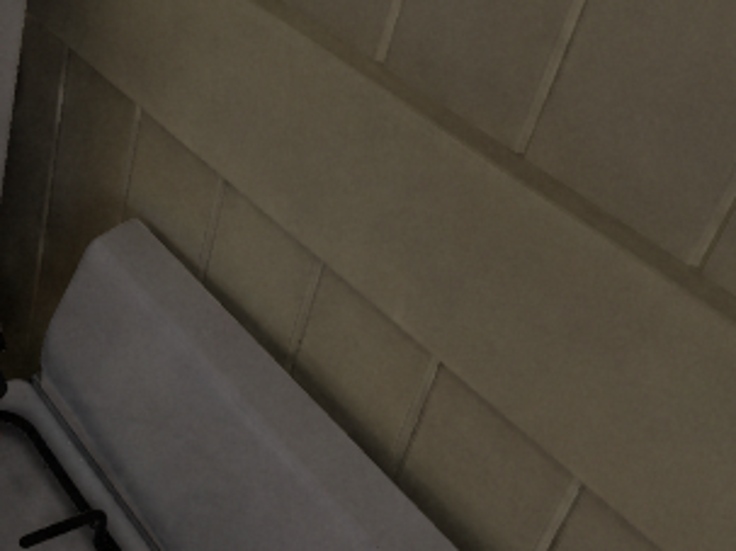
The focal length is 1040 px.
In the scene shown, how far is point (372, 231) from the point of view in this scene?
48.4 cm

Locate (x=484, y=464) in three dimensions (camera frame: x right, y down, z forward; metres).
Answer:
(0.053, 0.086, 0.503)

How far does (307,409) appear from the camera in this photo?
547 millimetres

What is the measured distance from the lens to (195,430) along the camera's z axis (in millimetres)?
555

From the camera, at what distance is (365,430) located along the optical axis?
1.822 ft

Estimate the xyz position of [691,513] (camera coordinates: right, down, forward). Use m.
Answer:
(0.117, 0.086, 0.410)

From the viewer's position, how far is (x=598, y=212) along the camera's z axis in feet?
1.37

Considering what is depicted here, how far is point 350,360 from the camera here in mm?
549

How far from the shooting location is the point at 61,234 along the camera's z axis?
2.390 feet

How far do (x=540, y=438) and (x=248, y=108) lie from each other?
0.694 ft

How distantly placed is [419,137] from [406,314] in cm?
8.4

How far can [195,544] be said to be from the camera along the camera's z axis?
0.55 metres

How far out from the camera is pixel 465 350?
0.47 meters

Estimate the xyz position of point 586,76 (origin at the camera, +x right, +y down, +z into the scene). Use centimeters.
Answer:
(8.4, -7.8, 40.9)
